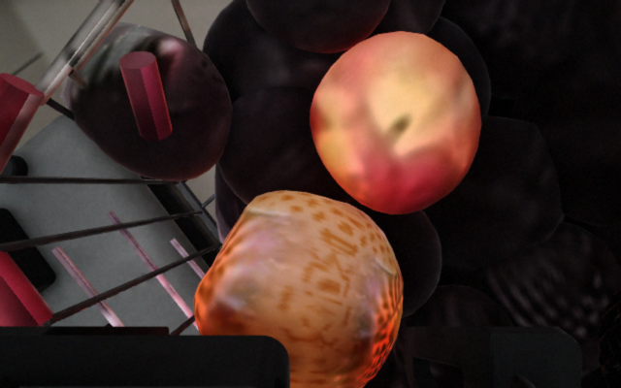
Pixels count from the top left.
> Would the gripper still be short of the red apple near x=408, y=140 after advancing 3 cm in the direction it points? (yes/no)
no
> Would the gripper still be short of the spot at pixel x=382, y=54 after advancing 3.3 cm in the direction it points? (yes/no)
no
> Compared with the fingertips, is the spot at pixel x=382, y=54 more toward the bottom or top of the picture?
top
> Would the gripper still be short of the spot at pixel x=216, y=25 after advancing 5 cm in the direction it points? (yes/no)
yes
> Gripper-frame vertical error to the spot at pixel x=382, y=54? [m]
up 0.110
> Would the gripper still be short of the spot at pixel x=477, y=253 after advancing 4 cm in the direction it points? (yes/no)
yes
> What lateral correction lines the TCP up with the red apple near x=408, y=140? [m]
right 0.047
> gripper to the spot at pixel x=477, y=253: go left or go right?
right
